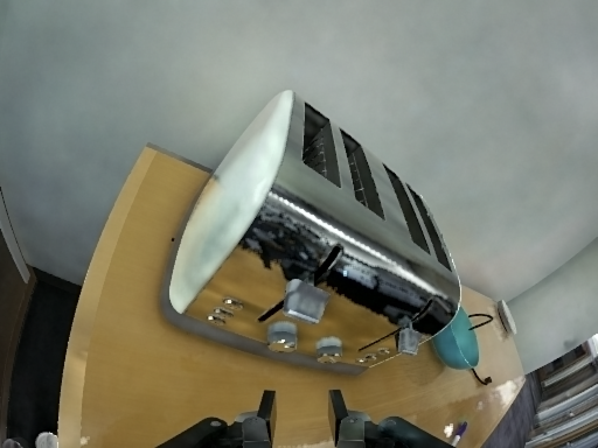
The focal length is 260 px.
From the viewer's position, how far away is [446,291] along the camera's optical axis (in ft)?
0.75

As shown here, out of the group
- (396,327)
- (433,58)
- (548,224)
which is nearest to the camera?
(396,327)

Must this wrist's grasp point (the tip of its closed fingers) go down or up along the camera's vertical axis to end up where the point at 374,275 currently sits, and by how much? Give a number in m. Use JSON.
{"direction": "up", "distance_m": 0.081}

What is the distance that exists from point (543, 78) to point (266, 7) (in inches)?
20.12

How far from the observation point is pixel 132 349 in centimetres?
17.9

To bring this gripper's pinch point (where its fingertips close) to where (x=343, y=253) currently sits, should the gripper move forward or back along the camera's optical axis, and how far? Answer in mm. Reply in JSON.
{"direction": "forward", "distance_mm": 21}

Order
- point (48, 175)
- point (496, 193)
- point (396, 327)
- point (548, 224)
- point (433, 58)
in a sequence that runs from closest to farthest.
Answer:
point (396, 327) < point (433, 58) < point (48, 175) < point (496, 193) < point (548, 224)

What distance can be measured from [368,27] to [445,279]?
0.31 meters

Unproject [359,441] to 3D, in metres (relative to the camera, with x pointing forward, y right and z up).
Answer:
(0.083, 0.025, -0.091)

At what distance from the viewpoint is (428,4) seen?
0.23 meters

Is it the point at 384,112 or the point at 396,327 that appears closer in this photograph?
the point at 396,327

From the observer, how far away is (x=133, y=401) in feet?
0.50

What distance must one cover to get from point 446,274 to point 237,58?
0.35 m

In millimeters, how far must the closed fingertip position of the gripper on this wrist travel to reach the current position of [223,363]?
110

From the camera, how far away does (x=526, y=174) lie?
0.49 metres

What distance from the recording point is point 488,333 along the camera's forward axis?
0.82 metres

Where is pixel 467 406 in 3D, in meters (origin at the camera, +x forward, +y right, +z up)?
(0.433, 0.402, -0.435)

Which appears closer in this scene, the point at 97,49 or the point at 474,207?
the point at 97,49

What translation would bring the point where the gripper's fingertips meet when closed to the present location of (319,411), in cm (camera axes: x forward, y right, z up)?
(10.2, 2.1, -9.6)

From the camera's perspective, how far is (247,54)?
0.929ft

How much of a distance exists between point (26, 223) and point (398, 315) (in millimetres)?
835

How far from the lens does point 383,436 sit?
0.09 metres

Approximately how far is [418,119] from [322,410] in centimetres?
43.9

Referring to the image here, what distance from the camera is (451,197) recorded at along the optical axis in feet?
1.75

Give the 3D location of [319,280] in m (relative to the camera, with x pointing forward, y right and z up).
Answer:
(0.175, 0.014, -0.038)

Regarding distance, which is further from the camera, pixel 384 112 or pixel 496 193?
pixel 496 193

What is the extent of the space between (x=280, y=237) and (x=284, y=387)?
0.19 metres
